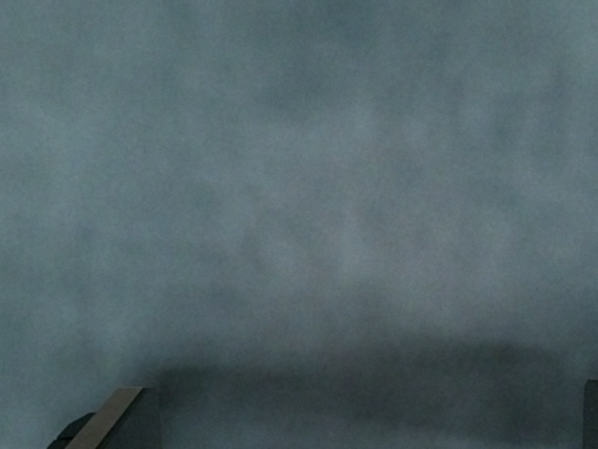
What's the range from the camera to pixel x=78, y=429, in centimetres? A rough figure will do. around 13 centimeters
depth of pixel x=122, y=419
Measure in centimetres. A rough figure will do. around 13 centimeters
Checking: how far is pixel x=131, y=422 from my camera right now, in centimetres? A rough figure will do. around 13 centimeters
What's the distance to pixel x=119, y=405 from the camera position, in centimetres? A rough figure will do. around 13 centimeters
Need depth of pixel x=587, y=412 from the camera. Measure in centimetres. A rough figure will do. around 14 centimeters
